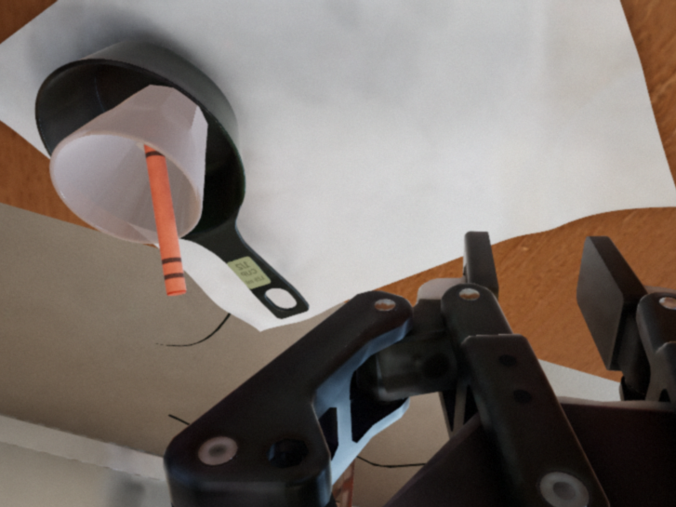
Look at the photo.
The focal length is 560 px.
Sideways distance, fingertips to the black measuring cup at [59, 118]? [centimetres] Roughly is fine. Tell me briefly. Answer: 19 centimetres to the left, approximately.
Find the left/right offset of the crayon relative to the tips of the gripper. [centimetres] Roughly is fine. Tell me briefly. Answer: 15 centimetres to the left to line up with the crayon.
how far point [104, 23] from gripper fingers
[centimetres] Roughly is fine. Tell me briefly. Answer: Looks like 21 centimetres.
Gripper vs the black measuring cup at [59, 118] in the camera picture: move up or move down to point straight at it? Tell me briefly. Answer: Up in the wrist-cam view.
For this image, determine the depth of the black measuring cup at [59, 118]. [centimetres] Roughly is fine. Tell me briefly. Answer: Somewhere near 24 centimetres.
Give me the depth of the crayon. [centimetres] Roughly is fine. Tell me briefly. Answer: The depth is 24 centimetres.
